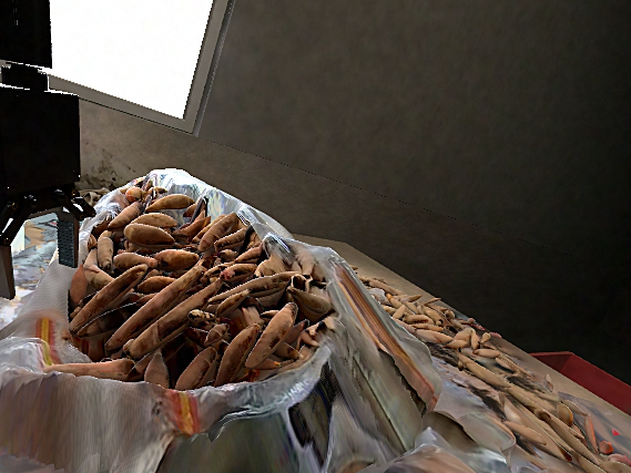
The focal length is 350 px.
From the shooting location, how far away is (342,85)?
59.43 inches

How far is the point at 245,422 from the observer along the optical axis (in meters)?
0.329

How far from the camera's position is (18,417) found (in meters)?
0.295

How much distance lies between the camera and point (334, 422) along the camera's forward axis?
41.5 centimetres

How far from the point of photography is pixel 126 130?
3.413 ft

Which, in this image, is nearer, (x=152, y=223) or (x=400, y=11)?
(x=152, y=223)

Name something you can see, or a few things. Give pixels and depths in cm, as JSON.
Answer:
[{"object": "sweet potatoes", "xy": [620, 465], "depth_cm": 72.6}]

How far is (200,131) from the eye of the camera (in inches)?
47.05

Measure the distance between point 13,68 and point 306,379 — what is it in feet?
1.398

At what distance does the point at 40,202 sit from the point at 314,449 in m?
0.393

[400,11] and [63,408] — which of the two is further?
[400,11]

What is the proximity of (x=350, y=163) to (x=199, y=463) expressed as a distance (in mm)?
1541

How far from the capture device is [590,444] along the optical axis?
85.4 centimetres

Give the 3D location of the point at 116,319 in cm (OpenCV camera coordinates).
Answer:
(-27.5, 11.4, 42.7)

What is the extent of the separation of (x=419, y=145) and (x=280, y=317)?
1739mm

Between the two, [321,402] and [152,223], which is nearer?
[321,402]

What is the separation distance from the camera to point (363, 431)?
1.527 feet

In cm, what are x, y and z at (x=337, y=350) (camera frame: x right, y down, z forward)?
(1.8, 15.0, 45.8)
